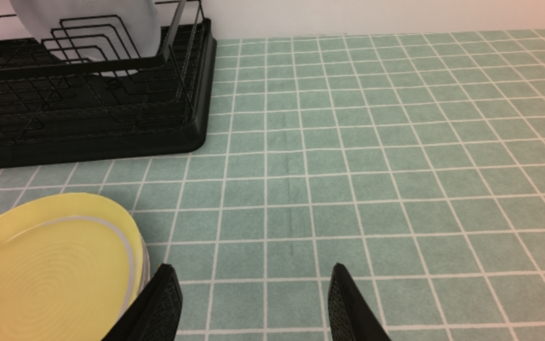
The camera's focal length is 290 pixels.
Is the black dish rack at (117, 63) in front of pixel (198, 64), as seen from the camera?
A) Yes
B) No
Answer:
A
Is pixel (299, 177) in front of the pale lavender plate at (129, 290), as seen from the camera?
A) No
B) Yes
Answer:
A
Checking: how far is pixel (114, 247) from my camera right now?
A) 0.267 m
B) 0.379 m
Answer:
A
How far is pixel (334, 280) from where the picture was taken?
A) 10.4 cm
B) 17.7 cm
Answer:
A
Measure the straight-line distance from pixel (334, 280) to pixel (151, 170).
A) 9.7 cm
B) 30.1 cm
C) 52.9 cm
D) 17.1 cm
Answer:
B
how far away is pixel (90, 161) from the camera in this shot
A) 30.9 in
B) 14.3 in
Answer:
B
